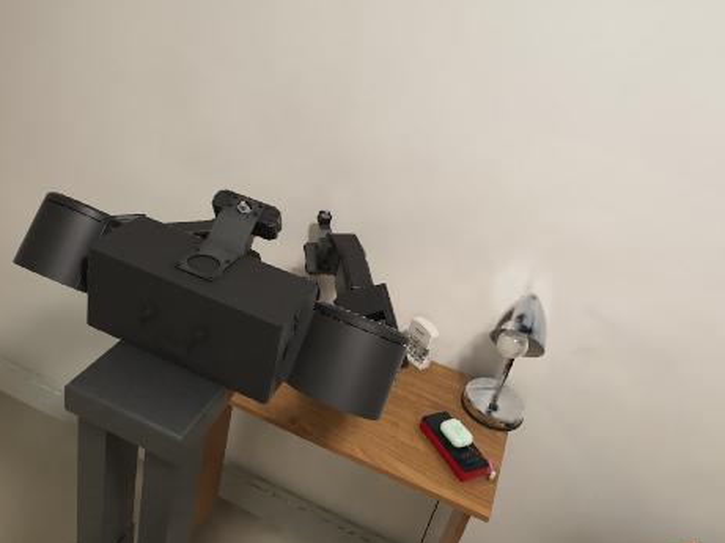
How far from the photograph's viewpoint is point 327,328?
0.737 m

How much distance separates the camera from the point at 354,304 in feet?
3.886

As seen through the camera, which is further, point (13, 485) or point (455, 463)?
point (13, 485)

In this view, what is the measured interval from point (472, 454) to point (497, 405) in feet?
0.589

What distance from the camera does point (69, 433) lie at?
85.06 inches

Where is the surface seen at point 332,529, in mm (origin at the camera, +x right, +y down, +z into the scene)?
(-92, 766, 1987)

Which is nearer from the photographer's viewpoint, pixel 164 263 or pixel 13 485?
pixel 164 263

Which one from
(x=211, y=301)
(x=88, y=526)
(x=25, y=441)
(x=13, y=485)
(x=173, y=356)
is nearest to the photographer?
(x=211, y=301)

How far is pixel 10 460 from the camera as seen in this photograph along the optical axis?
6.625 ft

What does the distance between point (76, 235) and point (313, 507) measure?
4.616 ft

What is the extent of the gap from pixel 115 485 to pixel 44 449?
1469 millimetres

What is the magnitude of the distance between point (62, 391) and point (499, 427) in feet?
4.774

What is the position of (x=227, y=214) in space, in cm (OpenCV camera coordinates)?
(-17.4, -7.2, 83.2)

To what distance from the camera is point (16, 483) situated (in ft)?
6.421

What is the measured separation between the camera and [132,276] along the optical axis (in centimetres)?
75.6

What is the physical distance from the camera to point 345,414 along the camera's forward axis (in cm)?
136.9

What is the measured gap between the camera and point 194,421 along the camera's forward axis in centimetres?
72.8
